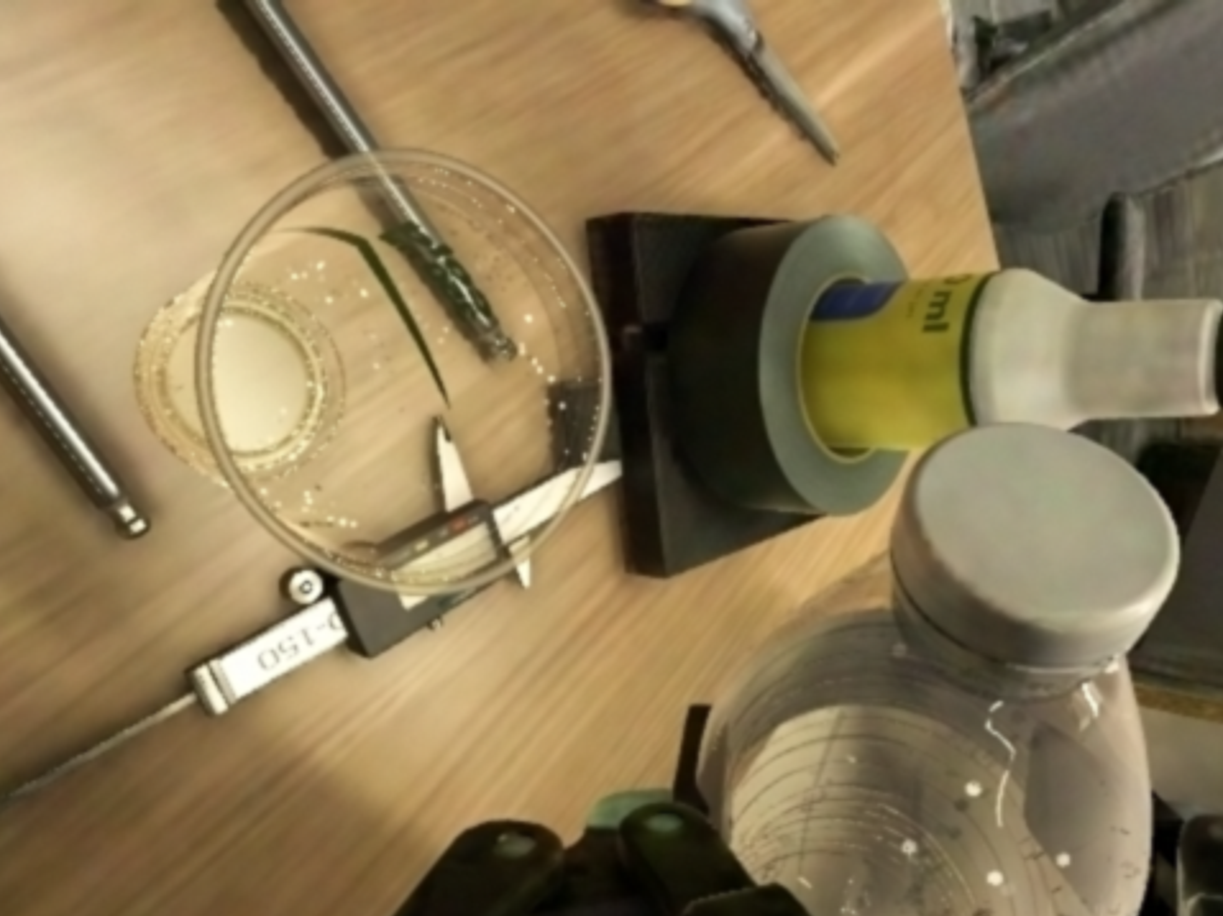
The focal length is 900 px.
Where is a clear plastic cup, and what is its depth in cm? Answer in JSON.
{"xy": [318, 390], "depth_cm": 28.1}
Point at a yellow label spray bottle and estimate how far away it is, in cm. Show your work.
Pixel: (1052, 339)
Opposite edges: (801, 374), (1214, 337)
Apparent size = √((1214 − 801)² + (374 − 337)²) = 415 px
Real size ≈ 14.4 cm
Distance from the camera = focal length × real size ÷ apparent size = 900 × 14.4 ÷ 415 = 31.2 cm
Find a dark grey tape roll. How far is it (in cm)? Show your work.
Pixel: (717, 392)
Opposite edges: (789, 223), (789, 511)
Apparent size = 511 − 223 = 288 px
Real size ≈ 11.5 cm
Distance from the camera = focal length × real size ÷ apparent size = 900 × 11.5 ÷ 288 = 35.9 cm
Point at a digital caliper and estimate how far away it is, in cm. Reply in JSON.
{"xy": [269, 651], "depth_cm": 27.2}
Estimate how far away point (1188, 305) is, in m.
0.290
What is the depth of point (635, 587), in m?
0.396
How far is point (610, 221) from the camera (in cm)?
34.8
